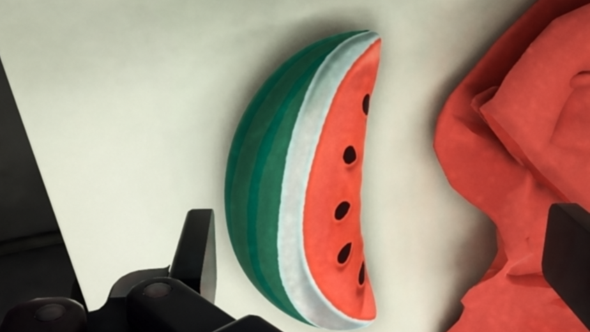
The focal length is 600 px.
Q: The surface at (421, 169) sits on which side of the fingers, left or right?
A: Right.
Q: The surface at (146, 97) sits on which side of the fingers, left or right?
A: Left.
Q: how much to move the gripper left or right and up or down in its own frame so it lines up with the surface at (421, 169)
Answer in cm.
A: Right by 4.1 cm / down by 2.1 cm.
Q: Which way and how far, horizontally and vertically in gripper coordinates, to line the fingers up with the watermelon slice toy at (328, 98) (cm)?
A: Left by 0.7 cm / up by 2.2 cm.
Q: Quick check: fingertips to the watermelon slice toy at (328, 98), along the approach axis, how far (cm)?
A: 5.5 cm.
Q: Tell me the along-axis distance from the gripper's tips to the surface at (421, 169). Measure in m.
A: 0.095 m.
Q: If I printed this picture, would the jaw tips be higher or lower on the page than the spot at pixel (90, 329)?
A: Higher.
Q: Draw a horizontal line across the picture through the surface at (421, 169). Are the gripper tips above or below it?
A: Below.
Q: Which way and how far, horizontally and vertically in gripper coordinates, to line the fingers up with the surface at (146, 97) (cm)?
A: Left by 8.0 cm / up by 1.3 cm.
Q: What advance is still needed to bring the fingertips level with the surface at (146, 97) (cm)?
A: 9.3 cm.
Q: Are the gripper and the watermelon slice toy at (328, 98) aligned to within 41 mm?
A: Yes.
